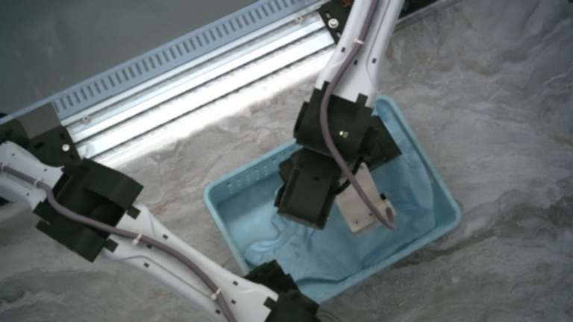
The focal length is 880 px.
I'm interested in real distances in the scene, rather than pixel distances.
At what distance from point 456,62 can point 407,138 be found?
0.184 meters

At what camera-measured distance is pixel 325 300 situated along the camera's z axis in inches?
44.81

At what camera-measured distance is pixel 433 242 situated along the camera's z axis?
1.251 metres

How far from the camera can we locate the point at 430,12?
133.4 cm

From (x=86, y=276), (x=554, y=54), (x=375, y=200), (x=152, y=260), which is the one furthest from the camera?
(x=554, y=54)

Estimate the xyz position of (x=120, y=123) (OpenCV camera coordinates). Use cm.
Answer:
(-24.4, -5.5, 128.8)

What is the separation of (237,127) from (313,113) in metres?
0.390

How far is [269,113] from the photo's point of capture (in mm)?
1288

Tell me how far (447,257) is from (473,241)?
45 mm

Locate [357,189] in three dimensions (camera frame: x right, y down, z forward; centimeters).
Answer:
(7.4, 3.0, 91.7)

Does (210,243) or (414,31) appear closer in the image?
(210,243)

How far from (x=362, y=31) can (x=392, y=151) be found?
24.7 cm

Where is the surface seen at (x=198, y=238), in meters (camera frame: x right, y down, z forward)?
(-0.125, 0.110, 1.241)

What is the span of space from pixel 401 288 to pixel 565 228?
256mm

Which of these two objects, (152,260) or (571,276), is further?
(571,276)

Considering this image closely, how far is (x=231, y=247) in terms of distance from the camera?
115.0cm

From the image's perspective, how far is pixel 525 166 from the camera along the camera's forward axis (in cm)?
128.1

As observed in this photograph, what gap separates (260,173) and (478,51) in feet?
1.264

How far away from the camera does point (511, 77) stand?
1.313 metres

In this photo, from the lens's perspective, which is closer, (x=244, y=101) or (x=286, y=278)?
(x=286, y=278)

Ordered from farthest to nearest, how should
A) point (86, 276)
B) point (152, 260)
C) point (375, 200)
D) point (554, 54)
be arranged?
point (554, 54), point (86, 276), point (375, 200), point (152, 260)

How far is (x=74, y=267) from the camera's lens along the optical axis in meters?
1.227

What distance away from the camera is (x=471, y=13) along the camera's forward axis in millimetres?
1336
